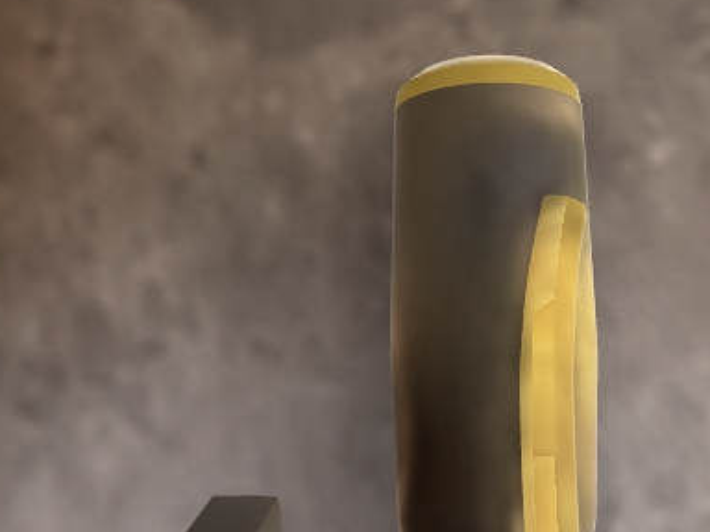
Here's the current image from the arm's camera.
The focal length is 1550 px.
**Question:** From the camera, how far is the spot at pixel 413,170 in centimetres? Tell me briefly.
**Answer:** About 22.6 cm.

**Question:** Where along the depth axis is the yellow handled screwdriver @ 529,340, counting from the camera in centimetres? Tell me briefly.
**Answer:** It's roughly 21.2 cm from the lens.

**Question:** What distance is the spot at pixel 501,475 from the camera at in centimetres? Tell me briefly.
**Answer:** Close to 21.0 cm.

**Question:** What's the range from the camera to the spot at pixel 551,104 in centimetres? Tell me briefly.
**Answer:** It's roughly 22.5 cm from the lens.

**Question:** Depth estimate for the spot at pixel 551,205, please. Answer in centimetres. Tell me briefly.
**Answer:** Approximately 21.8 cm.

